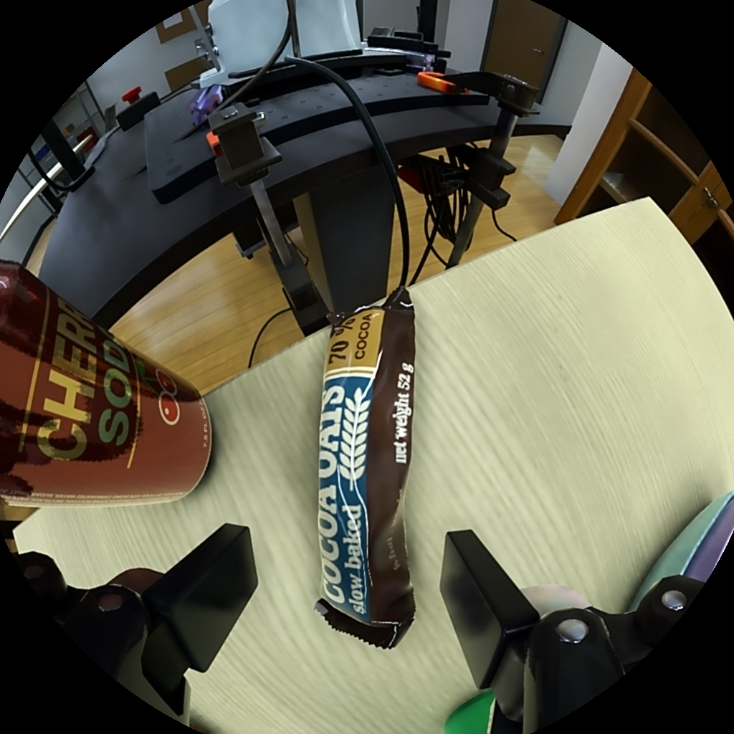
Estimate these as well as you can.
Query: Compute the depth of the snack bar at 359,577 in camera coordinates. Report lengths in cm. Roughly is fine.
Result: roughly 6 centimeters
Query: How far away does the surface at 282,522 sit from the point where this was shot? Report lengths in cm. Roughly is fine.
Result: roughly 9 centimeters
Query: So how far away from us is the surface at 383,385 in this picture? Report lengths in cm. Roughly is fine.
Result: roughly 8 centimeters
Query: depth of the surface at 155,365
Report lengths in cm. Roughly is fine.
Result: roughly 8 centimeters
